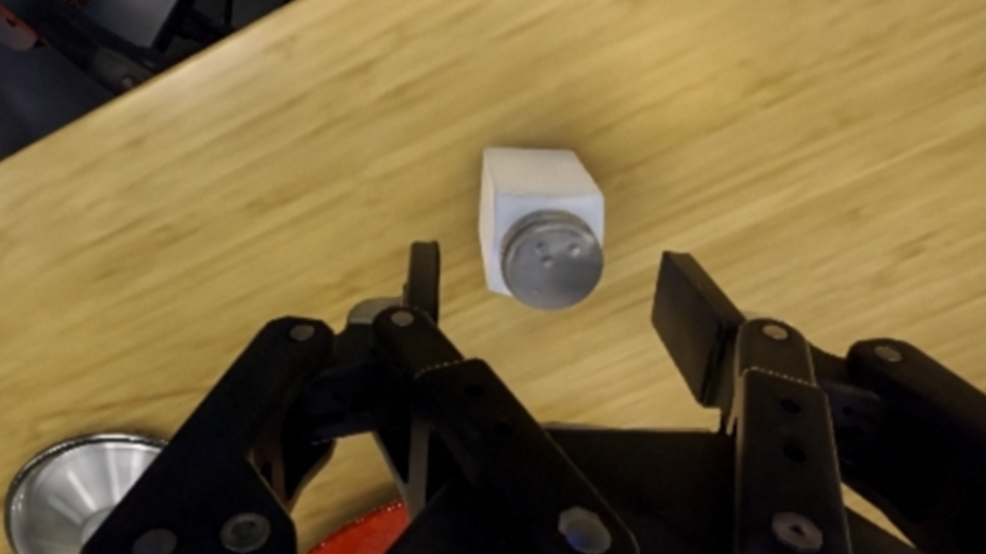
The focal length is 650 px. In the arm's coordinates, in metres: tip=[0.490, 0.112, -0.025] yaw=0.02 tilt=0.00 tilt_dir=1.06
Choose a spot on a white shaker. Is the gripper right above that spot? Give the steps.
White shaker: pixel (544, 264)
Going straight down, the gripper lands at: (538, 251)
Error right in the picture ≈ 0.003 m
Error up in the picture ≈ -0.004 m
Picture right, in the arm's axes = (cos(yaw), sin(yaw)) = (cos(0.02), sin(0.02)) = (1.000, 0.020)
Picture up, in the arm's axes = (-sin(yaw), cos(yaw)) = (-0.020, 1.000)
Move = error right · picture right + error up · picture up = 0.003 · (1.000, 0.020) + (-0.004) · (-0.020, 1.000) = (0.003, -0.004) m
Target = tip + move = (0.490, 0.112) + (0.003, -0.004) = (0.493, 0.108) m
Length of the move = √(0.003² + (-0.004)²) = 0.005 m
Lined up (within 0.02 m)? 0.005 < 0.02, so yes
